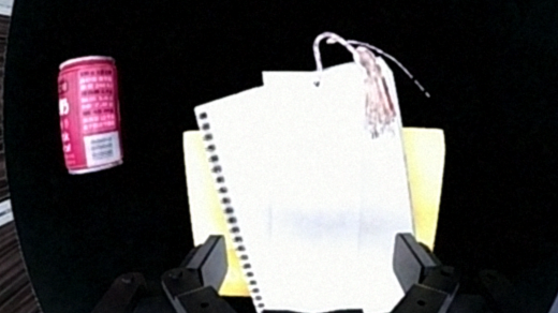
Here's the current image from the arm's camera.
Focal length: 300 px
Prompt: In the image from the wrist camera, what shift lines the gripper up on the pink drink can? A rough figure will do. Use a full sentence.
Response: The alignment correction needed for the pink drink can in the gripper's frame is 16 centimeters to the left and 8 centimeters up.

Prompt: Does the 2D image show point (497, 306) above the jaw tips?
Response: No.

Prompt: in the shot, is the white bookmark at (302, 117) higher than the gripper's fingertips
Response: Yes.

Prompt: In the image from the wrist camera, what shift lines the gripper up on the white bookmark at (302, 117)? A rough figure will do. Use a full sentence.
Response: The alignment correction needed for the white bookmark in the gripper's frame is 1 centimeter to the left and 6 centimeters up.

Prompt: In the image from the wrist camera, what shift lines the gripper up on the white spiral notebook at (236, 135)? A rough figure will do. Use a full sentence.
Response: The alignment correction needed for the white spiral notebook at (236, 135) in the gripper's frame is 5 centimeters to the left and 5 centimeters up.

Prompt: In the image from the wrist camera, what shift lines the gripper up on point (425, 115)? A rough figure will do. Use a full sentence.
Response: The alignment correction needed for point (425, 115) in the gripper's frame is 9 centimeters to the right and 7 centimeters up.

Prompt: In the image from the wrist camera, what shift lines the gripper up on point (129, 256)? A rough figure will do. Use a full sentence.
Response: The alignment correction needed for point (129, 256) in the gripper's frame is 18 centimeters to the left and 6 centimeters down.

